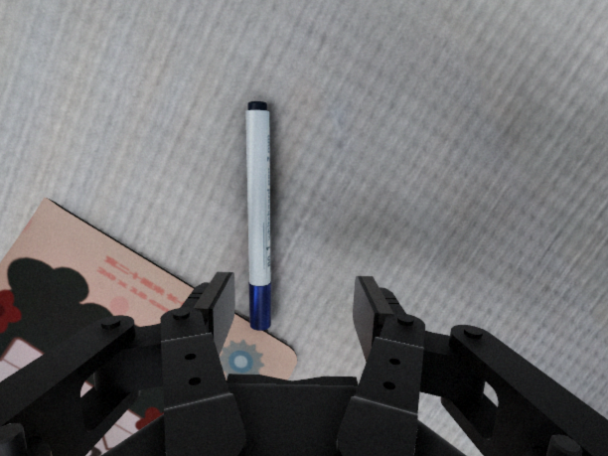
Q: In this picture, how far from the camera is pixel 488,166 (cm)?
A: Roughly 22.8 centimetres.
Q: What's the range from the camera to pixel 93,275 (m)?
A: Roughly 0.232 metres.
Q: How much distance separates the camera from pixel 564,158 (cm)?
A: Roughly 22.7 centimetres.
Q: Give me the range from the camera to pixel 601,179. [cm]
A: Roughly 23.1 centimetres.
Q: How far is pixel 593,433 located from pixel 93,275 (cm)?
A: Roughly 25.3 centimetres.
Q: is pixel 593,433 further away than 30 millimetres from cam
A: Yes.
